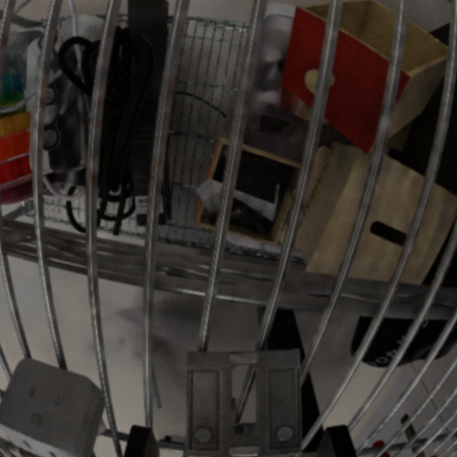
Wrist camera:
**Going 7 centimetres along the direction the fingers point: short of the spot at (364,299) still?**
no

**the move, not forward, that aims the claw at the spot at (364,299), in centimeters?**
5.0 to the right; 3.9 up

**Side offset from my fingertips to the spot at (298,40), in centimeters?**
5.7 to the right

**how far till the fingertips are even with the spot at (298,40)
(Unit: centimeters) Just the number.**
21.3

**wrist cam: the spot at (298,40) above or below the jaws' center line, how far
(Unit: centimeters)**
18.1 up

